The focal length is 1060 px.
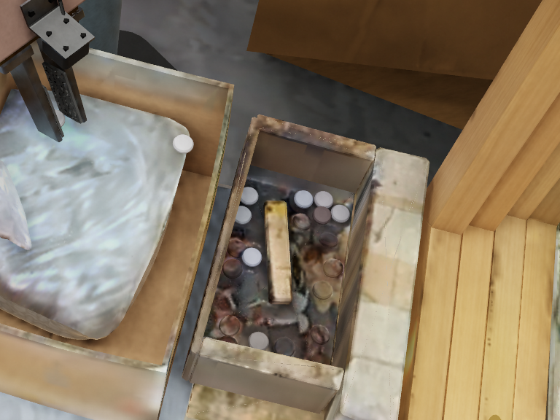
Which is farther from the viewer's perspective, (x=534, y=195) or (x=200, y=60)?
(x=200, y=60)

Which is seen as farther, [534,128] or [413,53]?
[413,53]

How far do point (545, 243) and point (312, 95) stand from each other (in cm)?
110.6

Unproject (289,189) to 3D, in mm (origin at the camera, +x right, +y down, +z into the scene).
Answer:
(9, -17, 917)

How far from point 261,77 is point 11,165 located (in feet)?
3.77

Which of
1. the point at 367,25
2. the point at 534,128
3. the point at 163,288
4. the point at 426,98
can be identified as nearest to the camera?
the point at 534,128

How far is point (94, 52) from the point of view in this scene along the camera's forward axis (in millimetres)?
821

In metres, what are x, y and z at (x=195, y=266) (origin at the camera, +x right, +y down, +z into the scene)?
(-0.061, 0.041, 0.758)

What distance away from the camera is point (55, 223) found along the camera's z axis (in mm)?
804

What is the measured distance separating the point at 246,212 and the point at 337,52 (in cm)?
87.1

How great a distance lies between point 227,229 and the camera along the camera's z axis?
2.697 feet

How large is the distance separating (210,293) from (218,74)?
1173 millimetres

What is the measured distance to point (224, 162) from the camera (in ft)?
6.03

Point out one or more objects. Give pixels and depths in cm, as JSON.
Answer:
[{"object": "light yellow stick", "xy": [278, 273], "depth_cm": 86.4}]

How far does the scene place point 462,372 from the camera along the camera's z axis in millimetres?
807

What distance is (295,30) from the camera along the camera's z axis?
1699 millimetres

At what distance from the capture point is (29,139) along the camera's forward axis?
32.61 inches

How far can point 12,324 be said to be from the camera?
0.84m
